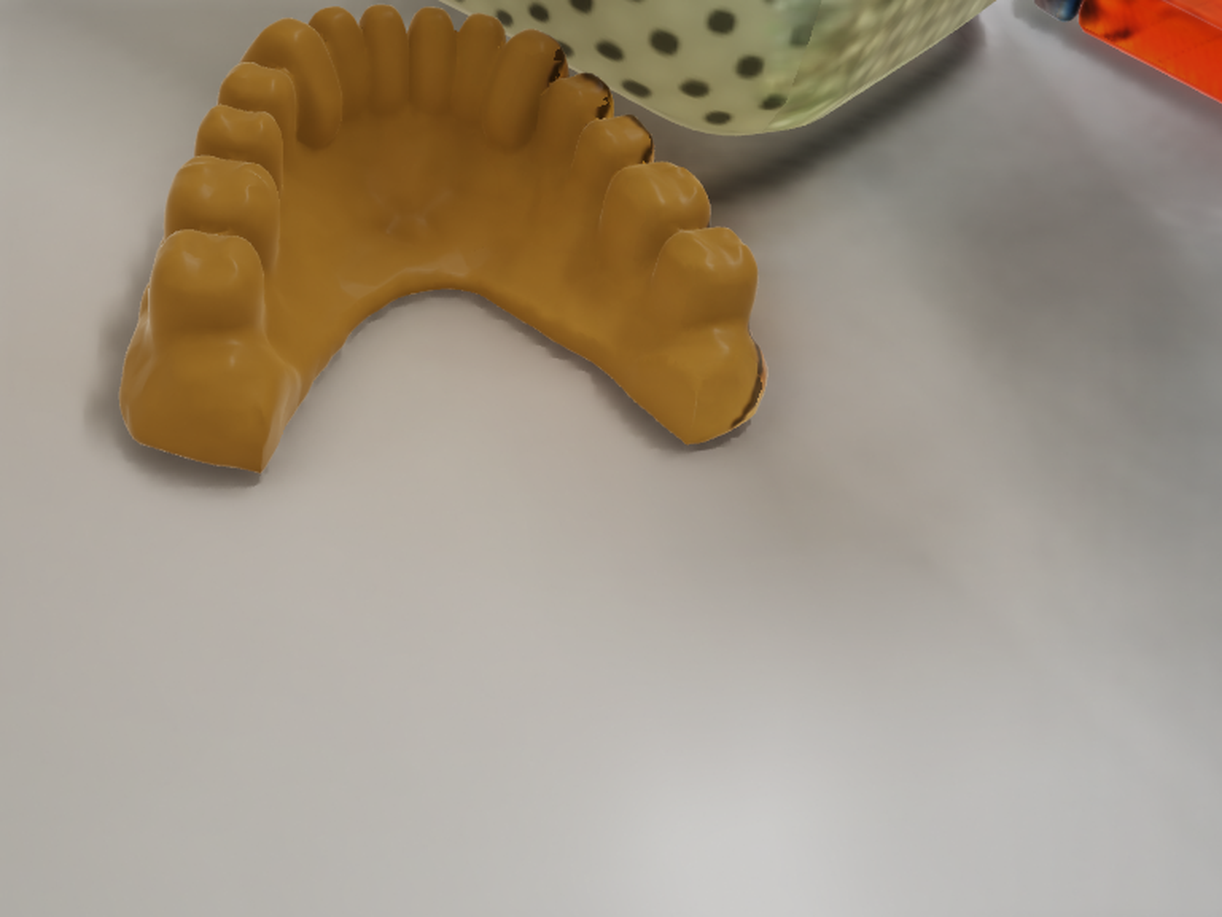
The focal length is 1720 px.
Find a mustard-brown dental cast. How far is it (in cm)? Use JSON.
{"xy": [389, 140], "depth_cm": 19.0}
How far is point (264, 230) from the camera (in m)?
0.163
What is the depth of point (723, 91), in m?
0.203
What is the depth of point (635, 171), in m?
0.180
